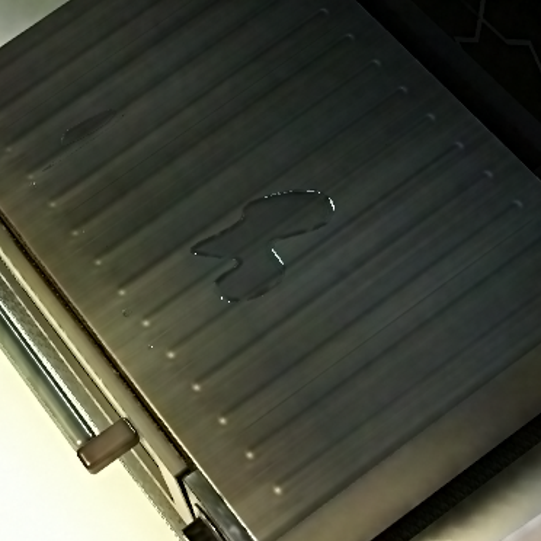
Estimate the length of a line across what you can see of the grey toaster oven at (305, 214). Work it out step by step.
Actual size ≈ 39.3 cm
Endpoints: (45, 410), (491, 76)
Size in pixels = √((491 - 45)² + (410 - 76)²) = 557 px
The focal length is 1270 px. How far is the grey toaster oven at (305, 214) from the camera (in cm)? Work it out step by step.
Distance from the camera = focal length · actual size / size in pixels = 1270 · 39.3 / 557 = 89.6 cm
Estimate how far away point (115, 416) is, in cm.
99.6
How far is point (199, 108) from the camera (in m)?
0.892
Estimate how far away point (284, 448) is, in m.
0.793
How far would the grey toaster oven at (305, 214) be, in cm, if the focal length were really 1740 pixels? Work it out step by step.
Distance from the camera = focal length · actual size / size in pixels = 1740 · 39.3 / 557 = 122.8 cm
